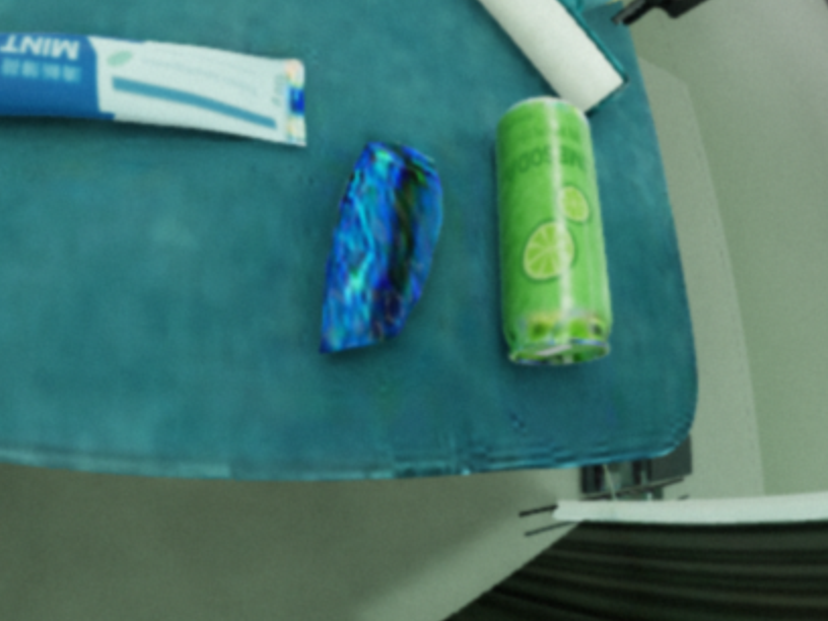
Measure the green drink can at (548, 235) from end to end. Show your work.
True size: about 15.3 cm
Endpoints: (535, 97), (562, 365)
Apparent size = sqrt((562 - 535)^2 + (365 - 97)^2) = 269 px
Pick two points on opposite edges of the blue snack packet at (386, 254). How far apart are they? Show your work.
True size: about 5.0 cm
Endpoints: (330, 240), (430, 265)
Apparent size = sqrt((430 - 330)^2 + (265 - 240)^2) = 103 px
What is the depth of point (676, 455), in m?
1.412
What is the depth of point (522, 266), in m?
0.287
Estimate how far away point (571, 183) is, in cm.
29.8
